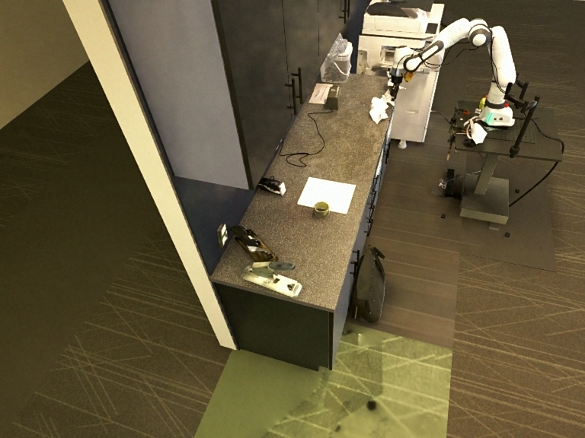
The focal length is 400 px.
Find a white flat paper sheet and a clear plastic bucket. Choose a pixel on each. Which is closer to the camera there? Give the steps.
White flat paper sheet: at (327, 192), depth ≈ 232.6 cm
Clear plastic bucket: at (340, 75), depth ≈ 304.8 cm
Comparison: 232.6 < 304.8
Closer: white flat paper sheet
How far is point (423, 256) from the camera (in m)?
3.024
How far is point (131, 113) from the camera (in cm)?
131.7
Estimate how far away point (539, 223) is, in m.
3.150
